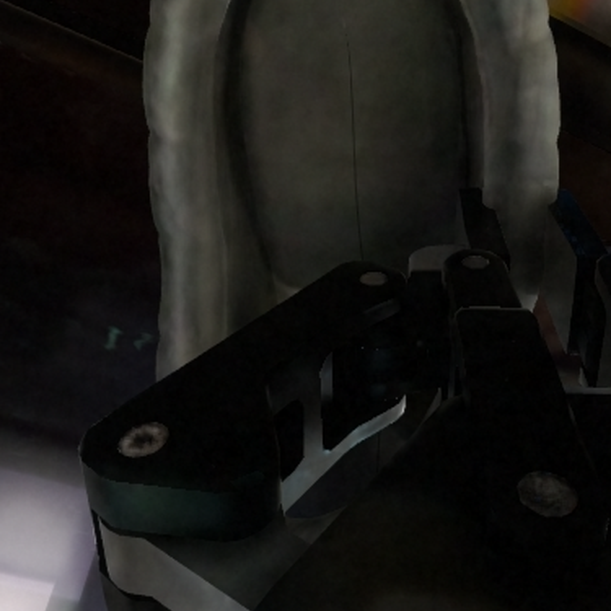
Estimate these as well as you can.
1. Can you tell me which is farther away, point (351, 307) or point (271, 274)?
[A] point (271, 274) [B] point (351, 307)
[A]
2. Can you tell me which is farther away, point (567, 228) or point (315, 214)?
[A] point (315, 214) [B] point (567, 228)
[A]
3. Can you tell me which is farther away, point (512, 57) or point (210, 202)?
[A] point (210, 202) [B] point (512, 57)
[A]
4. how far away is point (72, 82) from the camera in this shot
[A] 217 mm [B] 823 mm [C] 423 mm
[A]
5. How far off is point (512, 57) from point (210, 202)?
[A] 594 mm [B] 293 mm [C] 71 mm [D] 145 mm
[C]
